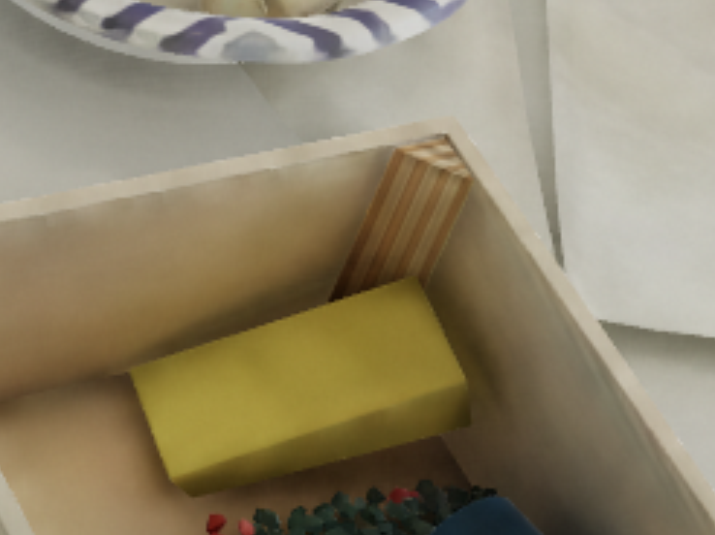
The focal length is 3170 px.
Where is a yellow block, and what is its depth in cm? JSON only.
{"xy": [225, 391], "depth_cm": 62.2}
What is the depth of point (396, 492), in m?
0.624
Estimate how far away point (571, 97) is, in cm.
73.8
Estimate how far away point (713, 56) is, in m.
0.763
